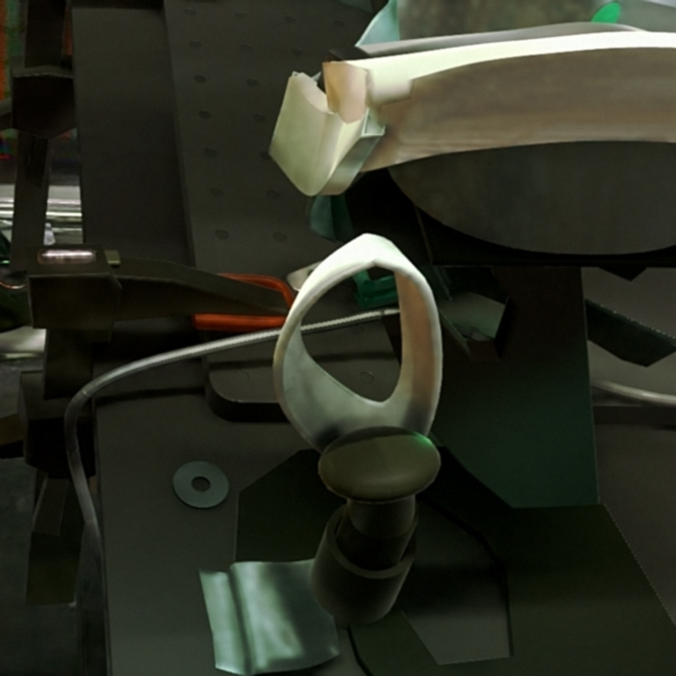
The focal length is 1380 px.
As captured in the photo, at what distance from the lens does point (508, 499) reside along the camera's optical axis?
0.53m

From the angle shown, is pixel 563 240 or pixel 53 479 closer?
pixel 563 240

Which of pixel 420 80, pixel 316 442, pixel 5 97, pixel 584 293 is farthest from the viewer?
pixel 5 97

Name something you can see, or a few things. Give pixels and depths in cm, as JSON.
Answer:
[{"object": "washer", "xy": [198, 470], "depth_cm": 52.1}]

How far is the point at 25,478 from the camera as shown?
4.933 ft

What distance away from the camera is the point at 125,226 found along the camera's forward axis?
60.1 centimetres

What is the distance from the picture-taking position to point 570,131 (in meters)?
0.37

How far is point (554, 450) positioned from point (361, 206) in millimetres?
135

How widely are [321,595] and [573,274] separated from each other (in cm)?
14.3

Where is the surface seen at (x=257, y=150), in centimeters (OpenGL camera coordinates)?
(-3.7, 8.6, -63.1)

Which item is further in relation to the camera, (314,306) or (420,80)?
(314,306)

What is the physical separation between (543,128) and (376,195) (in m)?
0.09

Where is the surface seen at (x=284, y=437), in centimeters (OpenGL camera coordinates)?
(-2.1, -3.9, -54.3)

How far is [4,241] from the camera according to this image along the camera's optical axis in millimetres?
1660

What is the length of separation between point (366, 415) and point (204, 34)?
0.30 metres

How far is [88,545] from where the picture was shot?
1351 mm

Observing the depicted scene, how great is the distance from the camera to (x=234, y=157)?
2.052 feet

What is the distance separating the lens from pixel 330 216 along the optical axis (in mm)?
557
